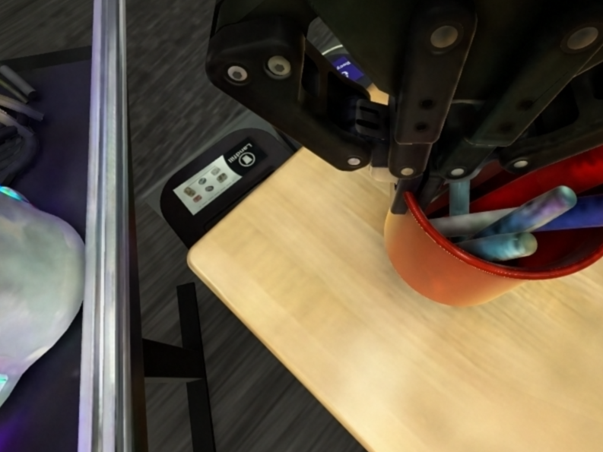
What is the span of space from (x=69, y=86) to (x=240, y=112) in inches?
45.54

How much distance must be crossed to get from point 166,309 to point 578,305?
4.014 feet

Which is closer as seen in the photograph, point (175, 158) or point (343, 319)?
point (343, 319)

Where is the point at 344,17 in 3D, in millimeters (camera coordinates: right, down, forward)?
(9, -42, 73)

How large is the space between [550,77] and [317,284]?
7.28 inches

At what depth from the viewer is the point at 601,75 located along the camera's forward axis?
10.2cm

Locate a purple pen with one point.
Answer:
(602, 213)

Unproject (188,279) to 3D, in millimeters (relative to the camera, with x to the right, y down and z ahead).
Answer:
(-383, 182, 1289)

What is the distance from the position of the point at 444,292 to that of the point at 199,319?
1.163 m

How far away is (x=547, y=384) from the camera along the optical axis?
208 millimetres

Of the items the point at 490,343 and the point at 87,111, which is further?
the point at 87,111

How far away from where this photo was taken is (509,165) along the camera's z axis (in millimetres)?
114

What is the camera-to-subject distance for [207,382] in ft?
3.814

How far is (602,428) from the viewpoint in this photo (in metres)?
0.198

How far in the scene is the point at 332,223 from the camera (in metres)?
0.255

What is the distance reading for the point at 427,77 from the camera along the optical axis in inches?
3.02

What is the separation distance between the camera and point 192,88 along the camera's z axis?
1.598 metres

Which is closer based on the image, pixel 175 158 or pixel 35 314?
pixel 35 314
